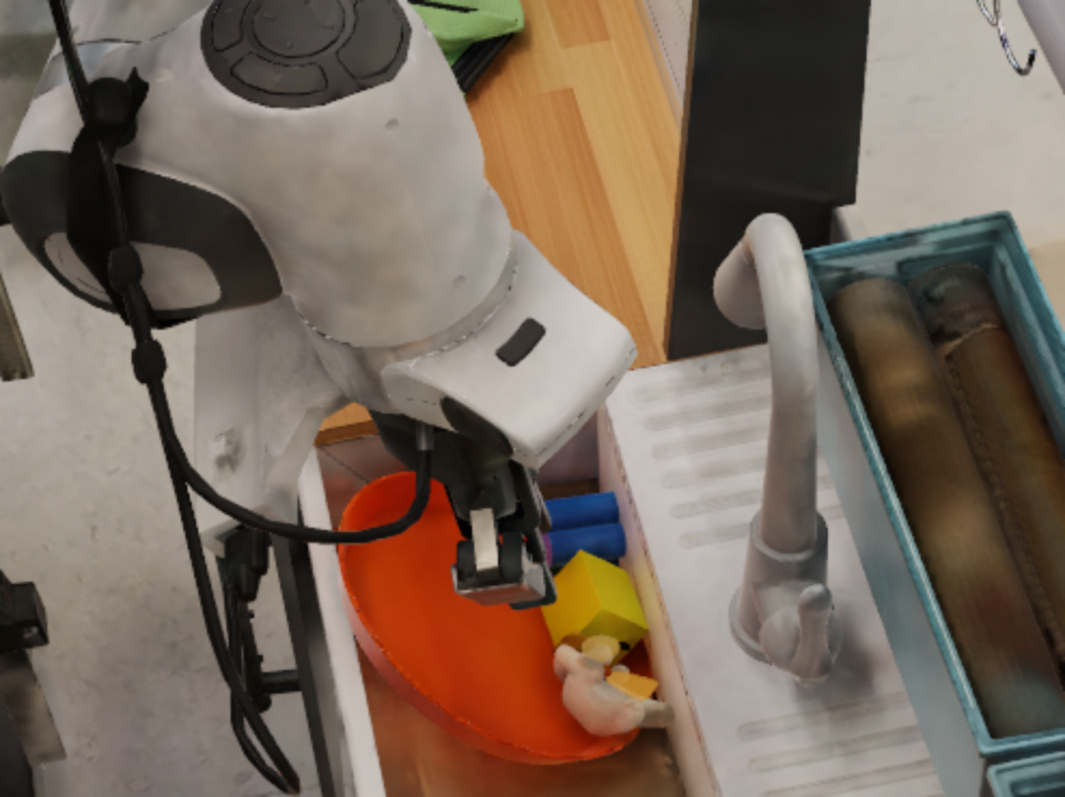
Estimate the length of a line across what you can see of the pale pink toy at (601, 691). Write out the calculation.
True size: about 3.6 cm
Edge pixels: (572, 714), (629, 671)
Apparent size = sqrt((629 - 572)^2 + (714 - 671)^2) = 71 px
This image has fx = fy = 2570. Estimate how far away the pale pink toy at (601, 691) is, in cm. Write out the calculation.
Depth = focal length * true size / apparent size = 2570 * 3.6 / 71 = 130.3 cm
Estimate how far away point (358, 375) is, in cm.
98.2
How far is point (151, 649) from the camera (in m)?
1.931
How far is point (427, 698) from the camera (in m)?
1.215
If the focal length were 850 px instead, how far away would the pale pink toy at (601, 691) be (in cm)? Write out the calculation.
Depth = focal length * true size / apparent size = 850 * 3.6 / 71 = 43.1 cm
